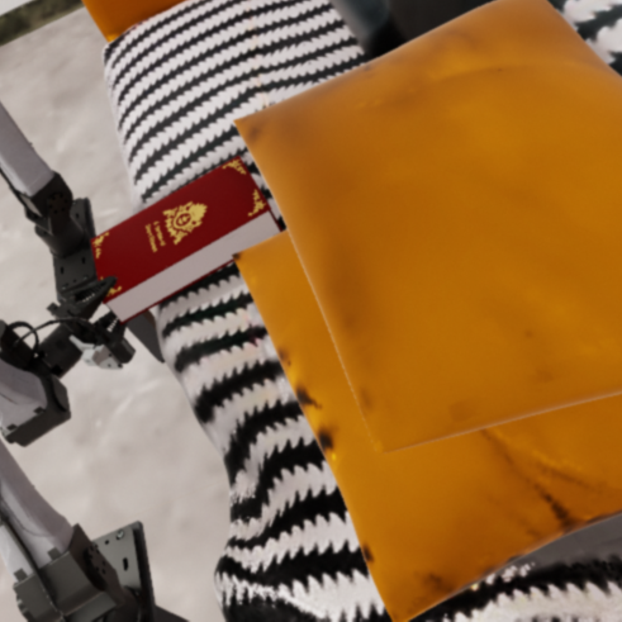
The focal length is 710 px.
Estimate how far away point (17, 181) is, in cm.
107.2
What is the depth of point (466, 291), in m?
0.506
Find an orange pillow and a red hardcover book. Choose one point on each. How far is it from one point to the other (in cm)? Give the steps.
Orange pillow: pixel (392, 189), depth ≈ 58.7 cm
Red hardcover book: pixel (224, 202), depth ≈ 105.7 cm
Difference in the image plane ≈ 16.8 cm
Depth difference = 105.7 - 58.7 = 47.0 cm
Straight-line distance = sqrt(difference in the image plane^2 + depth difference^2) = sqrt(16.8^2 + 47.0^2) = 49.9 cm
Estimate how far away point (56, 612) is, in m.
0.715
